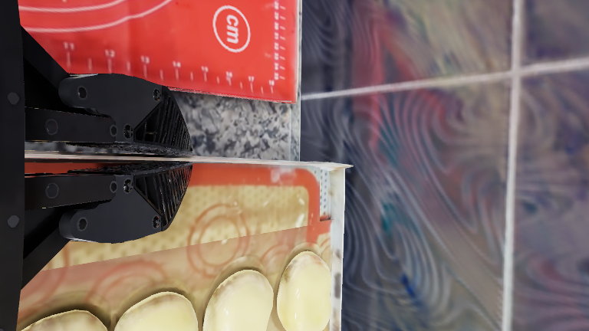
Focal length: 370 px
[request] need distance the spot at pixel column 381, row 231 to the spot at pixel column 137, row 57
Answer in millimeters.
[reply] Approx. 271mm
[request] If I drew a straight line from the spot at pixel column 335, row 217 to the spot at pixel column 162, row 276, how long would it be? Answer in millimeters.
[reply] Approx. 156mm
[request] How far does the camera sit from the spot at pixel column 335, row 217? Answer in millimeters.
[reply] Approx. 319mm
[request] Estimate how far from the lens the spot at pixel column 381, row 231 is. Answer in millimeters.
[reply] Approx. 373mm
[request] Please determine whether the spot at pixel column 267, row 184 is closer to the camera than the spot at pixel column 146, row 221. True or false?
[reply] False
